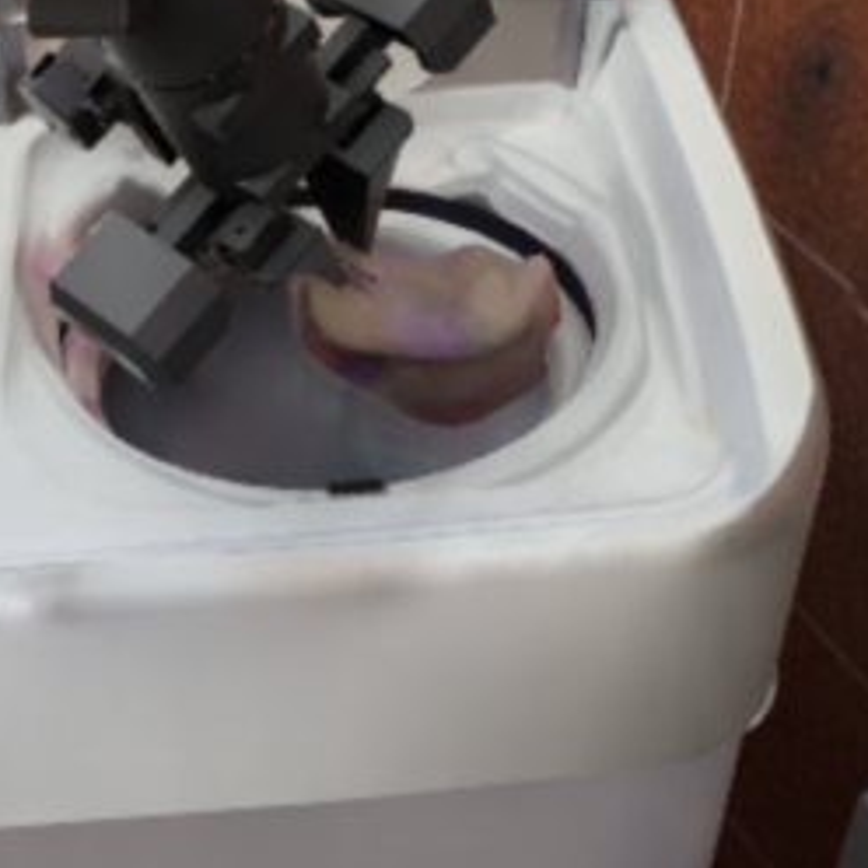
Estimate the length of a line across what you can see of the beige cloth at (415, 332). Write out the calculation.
Real span ≈ 10.5 cm
Edge pixels: (294, 324), (545, 341)
Span in pixels = √((545 - 294)² + (341 - 324)²) = 252 px
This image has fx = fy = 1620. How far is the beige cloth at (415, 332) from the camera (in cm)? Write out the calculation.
Distance = focal length · real span / span in pixels = 1620 · 10.5 / 252 = 67.5 cm
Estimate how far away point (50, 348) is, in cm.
63.1
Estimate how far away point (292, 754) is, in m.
0.555
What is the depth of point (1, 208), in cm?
65.6
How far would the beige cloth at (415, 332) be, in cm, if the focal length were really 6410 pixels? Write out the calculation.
Distance = focal length · real span / span in pixels = 6410 · 10.5 / 252 = 267.1 cm
